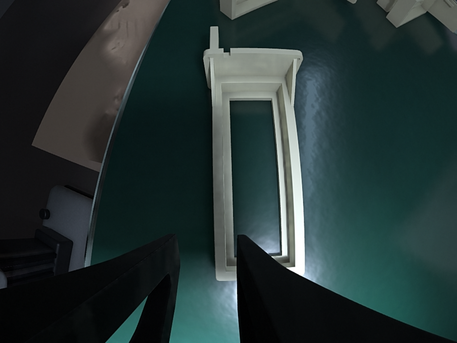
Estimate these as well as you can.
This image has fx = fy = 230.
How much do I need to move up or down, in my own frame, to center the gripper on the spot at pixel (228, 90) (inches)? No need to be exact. up 2 in
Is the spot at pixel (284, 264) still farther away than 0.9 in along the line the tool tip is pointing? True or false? true
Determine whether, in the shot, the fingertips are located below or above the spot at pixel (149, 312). above
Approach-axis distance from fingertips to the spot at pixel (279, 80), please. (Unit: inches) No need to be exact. about 4 in
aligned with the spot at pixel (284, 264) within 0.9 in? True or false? false
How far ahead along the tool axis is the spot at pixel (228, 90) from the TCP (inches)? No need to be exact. about 4 in
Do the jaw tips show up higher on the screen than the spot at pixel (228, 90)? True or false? false
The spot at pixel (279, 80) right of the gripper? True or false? true
